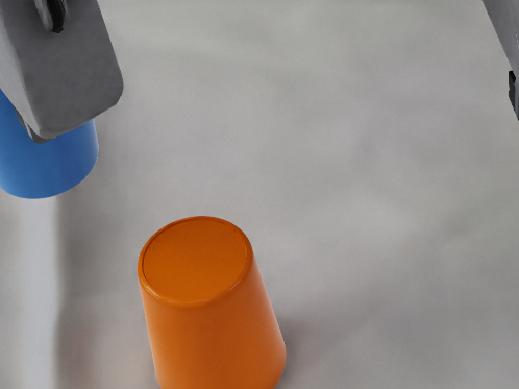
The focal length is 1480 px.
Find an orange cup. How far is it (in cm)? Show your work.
Location: (182, 269)
Edges: (148, 330), (269, 300)
Span in the image = √((269 − 148)² + (330 − 300)²) = 125 px
Actual span ≈ 5.7 cm
Depth = focal length × actual span ÷ span in the image = 1480 × 5.7 ÷ 125 = 67.5 cm
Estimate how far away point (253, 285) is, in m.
0.659
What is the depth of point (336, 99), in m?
0.824
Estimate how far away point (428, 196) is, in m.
0.771
